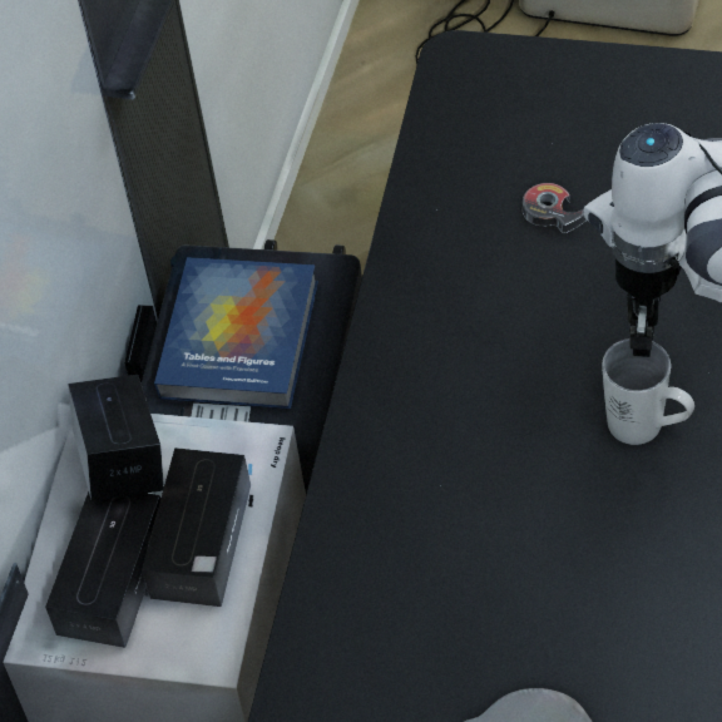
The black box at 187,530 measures 12 cm across.
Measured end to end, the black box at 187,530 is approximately 21 cm.
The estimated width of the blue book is 21 cm.
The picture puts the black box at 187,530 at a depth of 298 cm.
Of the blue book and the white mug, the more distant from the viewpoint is the blue book.
